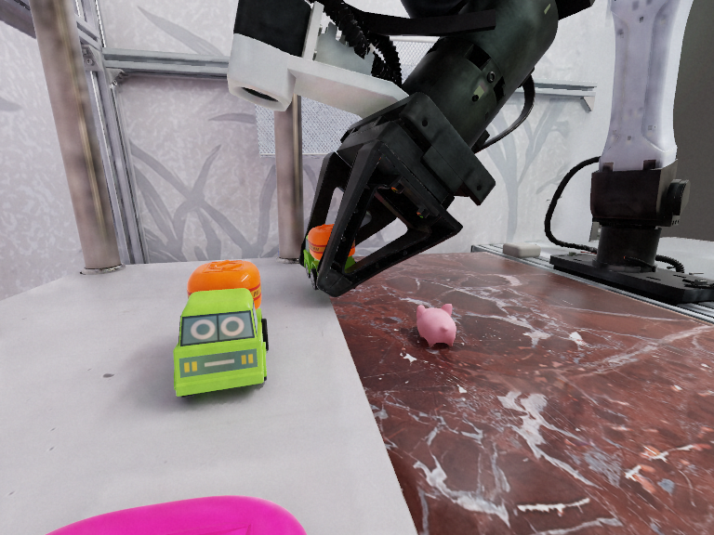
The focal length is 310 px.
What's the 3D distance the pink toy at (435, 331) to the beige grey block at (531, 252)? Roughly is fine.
0.44 m

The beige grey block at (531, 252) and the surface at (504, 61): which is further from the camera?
the beige grey block at (531, 252)

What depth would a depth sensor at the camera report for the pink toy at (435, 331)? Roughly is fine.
0.25 m

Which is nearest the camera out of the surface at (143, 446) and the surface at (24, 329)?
the surface at (143, 446)

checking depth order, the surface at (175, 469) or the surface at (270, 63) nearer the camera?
the surface at (175, 469)

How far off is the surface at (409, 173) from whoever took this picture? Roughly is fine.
0.15 m

